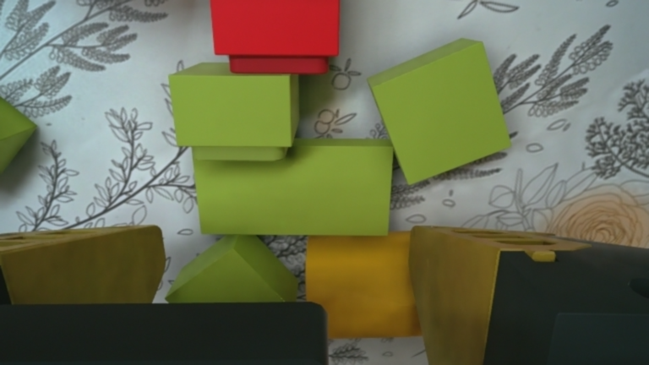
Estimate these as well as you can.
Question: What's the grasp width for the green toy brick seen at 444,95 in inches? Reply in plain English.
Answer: Looks like 1.3 inches.

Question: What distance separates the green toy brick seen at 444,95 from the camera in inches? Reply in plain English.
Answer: Its depth is about 4.8 inches.

